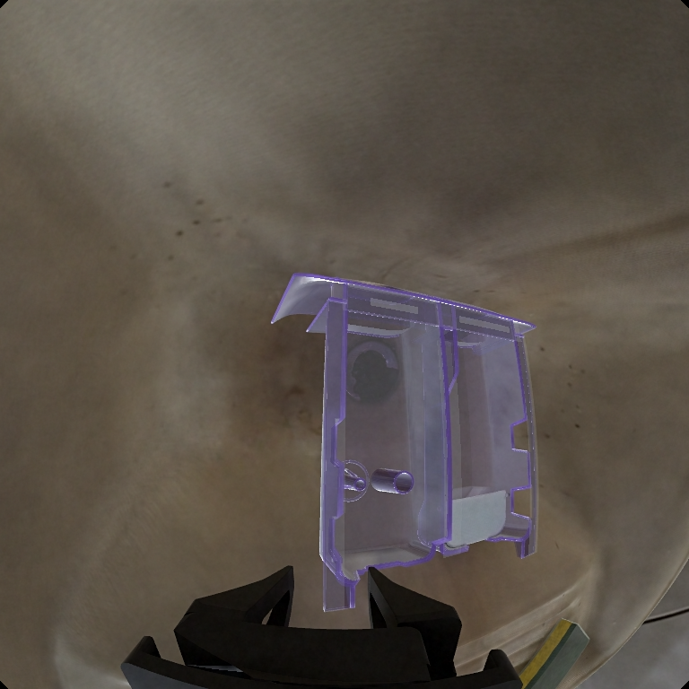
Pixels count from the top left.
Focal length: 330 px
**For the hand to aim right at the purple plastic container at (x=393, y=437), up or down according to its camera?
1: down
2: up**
2

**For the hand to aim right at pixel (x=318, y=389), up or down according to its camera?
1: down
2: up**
2

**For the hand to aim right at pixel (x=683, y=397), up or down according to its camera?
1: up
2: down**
1

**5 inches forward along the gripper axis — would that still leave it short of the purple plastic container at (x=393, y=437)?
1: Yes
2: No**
2

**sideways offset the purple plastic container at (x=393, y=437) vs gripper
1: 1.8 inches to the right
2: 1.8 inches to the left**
1

